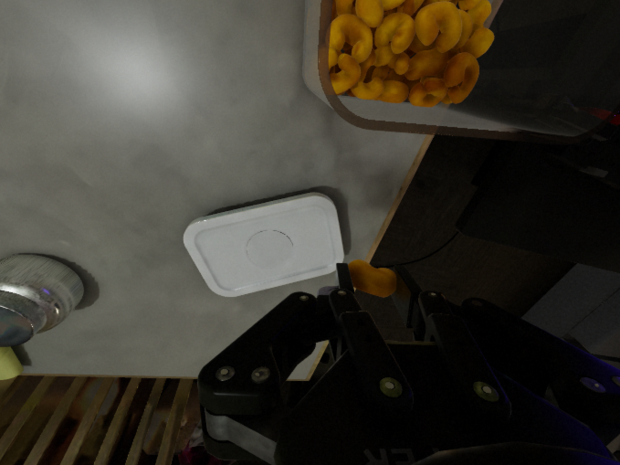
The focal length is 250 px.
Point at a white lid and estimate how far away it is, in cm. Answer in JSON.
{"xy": [233, 268], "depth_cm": 28.5}
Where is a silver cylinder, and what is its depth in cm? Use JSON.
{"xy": [5, 331], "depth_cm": 24.0}
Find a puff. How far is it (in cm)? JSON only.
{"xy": [359, 272], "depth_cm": 15.7}
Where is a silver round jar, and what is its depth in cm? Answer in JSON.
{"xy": [57, 280], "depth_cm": 26.4}
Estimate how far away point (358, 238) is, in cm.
33.1
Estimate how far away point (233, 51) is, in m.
0.212
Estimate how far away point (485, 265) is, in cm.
152.2
